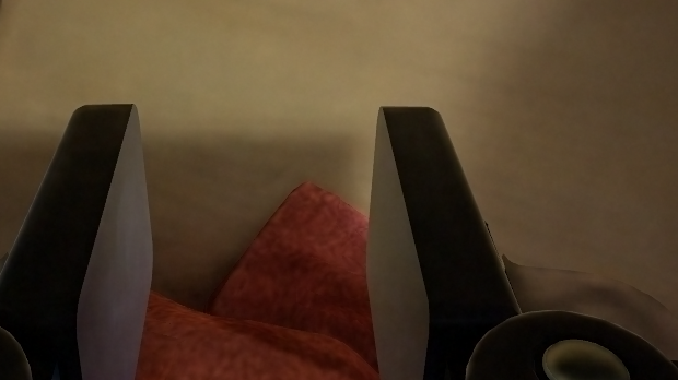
If I wanted my jaws lined up with the spot at (585, 176), how far would I slide sideways? Give it in m. A rough figure will do.
right 0.10
Suppose you drive the end effector forward by 0.08 m. Would you still come up short of the spot at (651, 171)?
yes
how far is the spot at (585, 176) in front of gripper along the direction its pointing
Give it in m. A rough figure will do. Just the number.
0.14
Am I to the right of the spot at (651, 171), meaning I should slide left?
no
